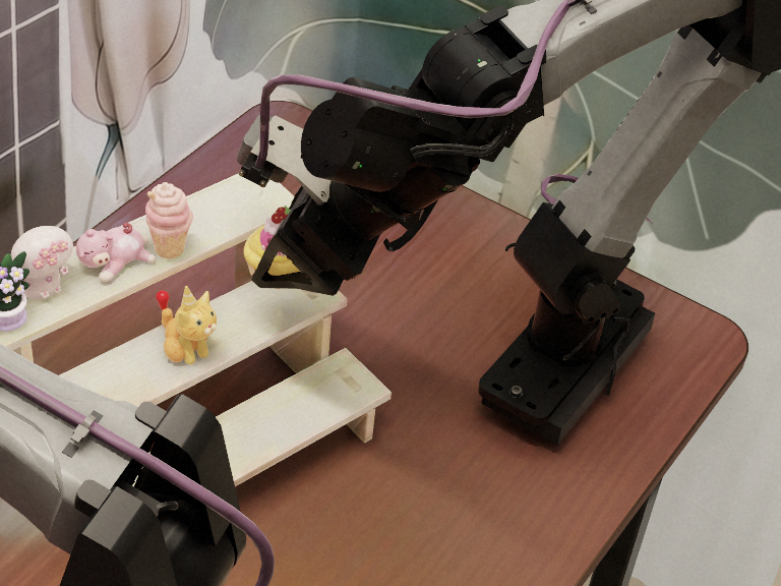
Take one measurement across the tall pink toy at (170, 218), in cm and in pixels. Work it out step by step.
Physical size ~ 3.8 cm
Edge pixels: (148, 226), (192, 212)
Apparent size = sqrt((192 - 148)**2 + (226 - 212)**2) = 46 px
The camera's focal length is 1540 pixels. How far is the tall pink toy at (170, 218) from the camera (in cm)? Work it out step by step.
Depth = focal length * physical size / apparent size = 1540 * 3.8 / 46 = 127.2 cm
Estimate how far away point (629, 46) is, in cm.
114.6
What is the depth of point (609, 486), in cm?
135.0
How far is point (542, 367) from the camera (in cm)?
138.2
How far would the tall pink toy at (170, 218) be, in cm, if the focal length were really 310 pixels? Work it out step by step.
Depth = focal length * physical size / apparent size = 310 * 3.8 / 46 = 25.6 cm
